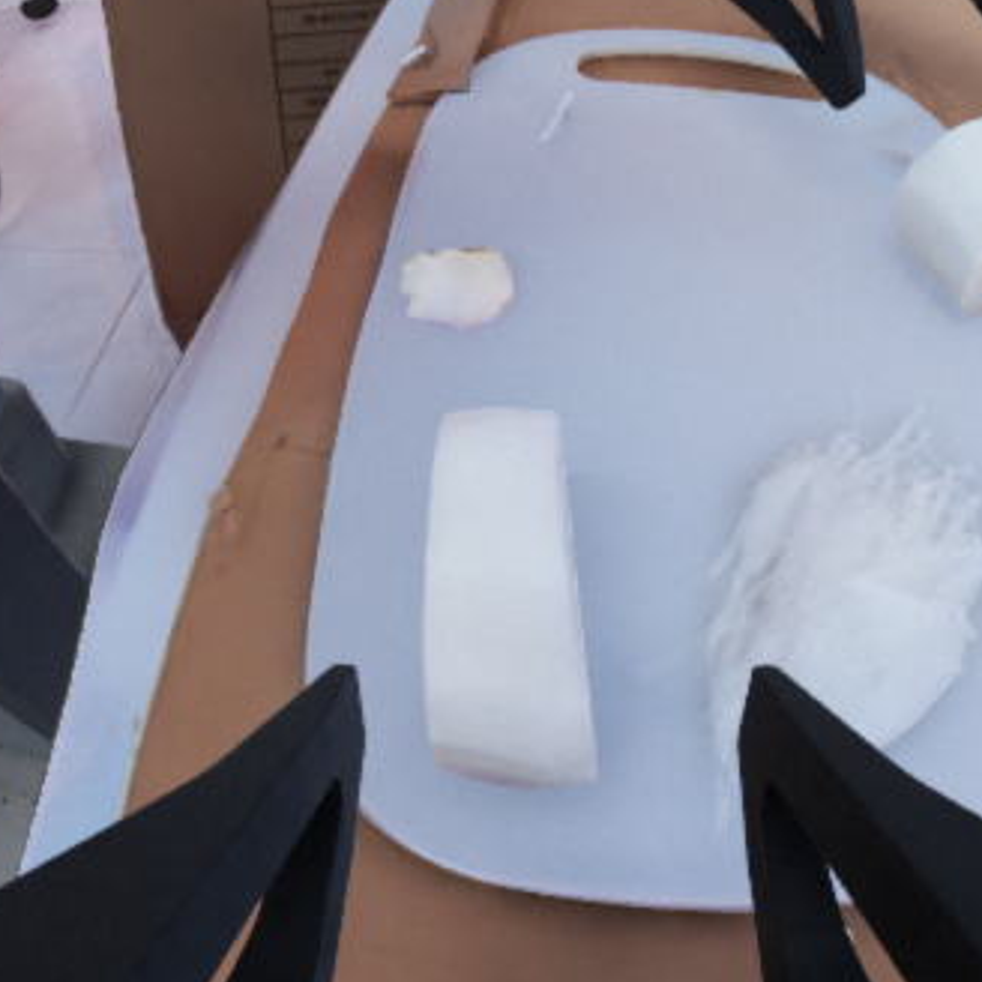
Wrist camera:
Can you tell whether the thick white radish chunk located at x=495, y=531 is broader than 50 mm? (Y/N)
N.
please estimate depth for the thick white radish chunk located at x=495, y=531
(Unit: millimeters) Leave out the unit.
145
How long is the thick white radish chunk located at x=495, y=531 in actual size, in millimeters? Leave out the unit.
71
